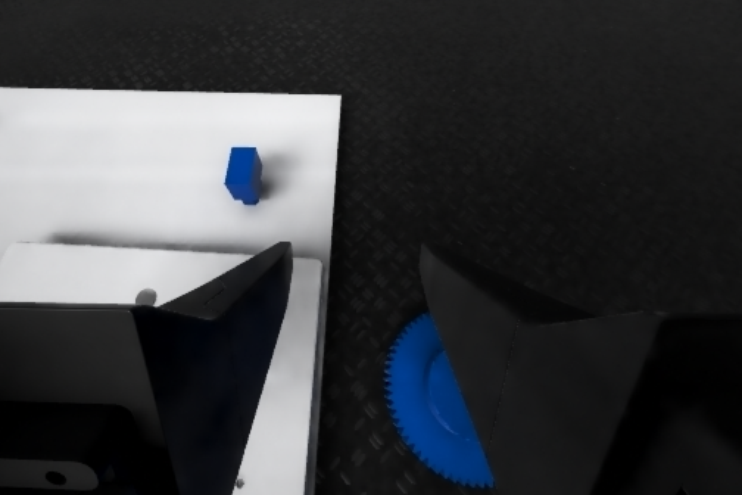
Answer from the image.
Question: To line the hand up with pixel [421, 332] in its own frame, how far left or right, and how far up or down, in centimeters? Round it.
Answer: Move the gripper 3 centimeters right and 4 centimeters down.

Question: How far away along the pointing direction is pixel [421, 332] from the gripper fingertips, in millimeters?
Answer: 15 millimeters in the pointing direction.

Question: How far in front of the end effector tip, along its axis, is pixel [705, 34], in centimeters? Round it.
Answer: 16 centimeters ahead.

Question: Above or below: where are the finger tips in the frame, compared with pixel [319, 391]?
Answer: In the frame, the finger tips are above pixel [319, 391].

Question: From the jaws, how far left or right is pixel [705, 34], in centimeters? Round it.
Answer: Something like 25 centimeters right.

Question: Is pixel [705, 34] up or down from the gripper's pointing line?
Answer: In the tool frame, the vertical direction toward pixel [705, 34] is up.

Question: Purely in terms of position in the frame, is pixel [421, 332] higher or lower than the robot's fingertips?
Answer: Pixel [421, 332] is lower in the frame.

